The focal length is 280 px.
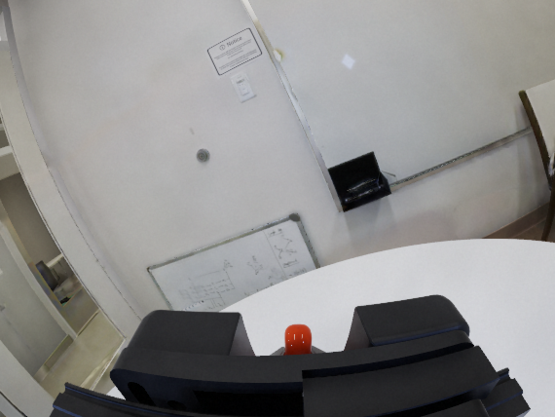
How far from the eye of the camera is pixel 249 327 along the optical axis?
0.43 m

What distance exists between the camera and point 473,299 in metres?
0.27

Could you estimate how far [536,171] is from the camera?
3.252 ft

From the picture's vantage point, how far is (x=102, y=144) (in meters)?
1.18

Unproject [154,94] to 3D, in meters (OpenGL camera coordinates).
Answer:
(-0.541, 0.492, -1.070)

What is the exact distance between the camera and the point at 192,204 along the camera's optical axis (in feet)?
4.08

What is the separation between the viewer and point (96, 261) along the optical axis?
4.447ft

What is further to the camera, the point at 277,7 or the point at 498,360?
the point at 277,7

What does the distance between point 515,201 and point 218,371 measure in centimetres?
160.2

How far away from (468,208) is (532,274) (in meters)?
1.06

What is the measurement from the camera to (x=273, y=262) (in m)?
1.28

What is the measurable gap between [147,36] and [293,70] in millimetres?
673

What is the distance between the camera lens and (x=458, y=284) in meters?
0.31

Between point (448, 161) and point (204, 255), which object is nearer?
point (448, 161)

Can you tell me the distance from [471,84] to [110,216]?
186.6 cm

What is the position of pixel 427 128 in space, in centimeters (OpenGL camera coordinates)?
(61.7, 32.8, -100.0)

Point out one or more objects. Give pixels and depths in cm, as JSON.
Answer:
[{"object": "armchair", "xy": [546, 110], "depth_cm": 76.5}]

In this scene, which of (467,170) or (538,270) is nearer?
(538,270)
